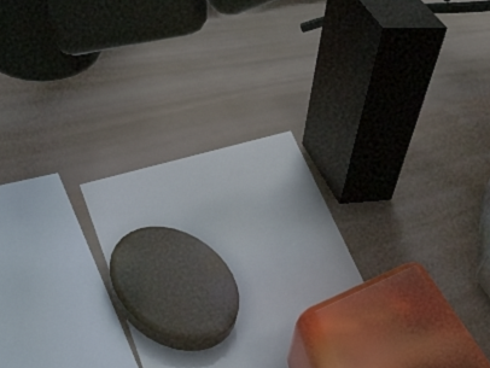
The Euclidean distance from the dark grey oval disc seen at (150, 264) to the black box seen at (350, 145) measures 13 centimeters.
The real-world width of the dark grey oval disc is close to 7 centimeters.
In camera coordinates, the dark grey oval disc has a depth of 36 centimeters.
